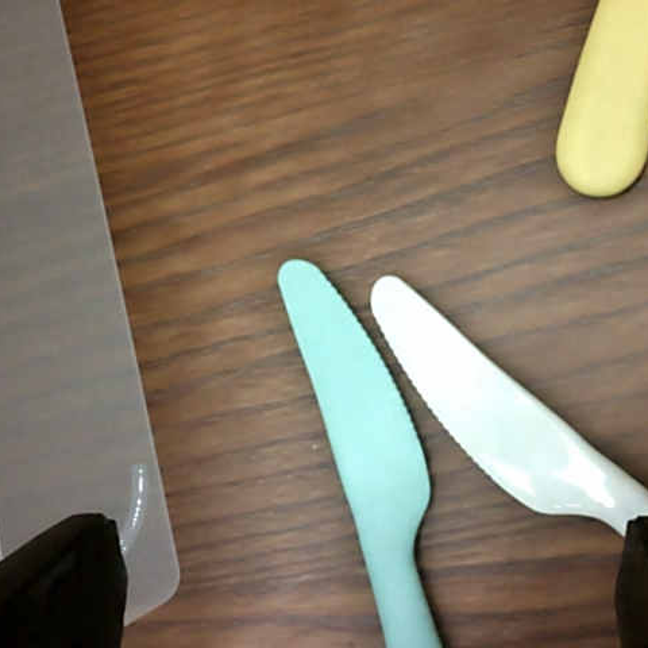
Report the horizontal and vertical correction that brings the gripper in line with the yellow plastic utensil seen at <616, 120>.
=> 0.055 m to the right, 0.009 m up
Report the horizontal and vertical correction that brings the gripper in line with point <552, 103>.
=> 0.042 m to the right, 0.010 m up
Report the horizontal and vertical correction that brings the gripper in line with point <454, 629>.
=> 0.016 m to the right, 0.103 m down
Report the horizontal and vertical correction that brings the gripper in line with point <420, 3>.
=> 0.008 m to the right, 0.030 m up
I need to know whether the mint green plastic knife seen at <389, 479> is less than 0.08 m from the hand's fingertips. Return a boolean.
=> false
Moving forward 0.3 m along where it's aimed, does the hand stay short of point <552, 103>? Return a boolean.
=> false
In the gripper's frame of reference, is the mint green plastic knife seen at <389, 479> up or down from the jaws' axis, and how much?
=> 0.070 m down
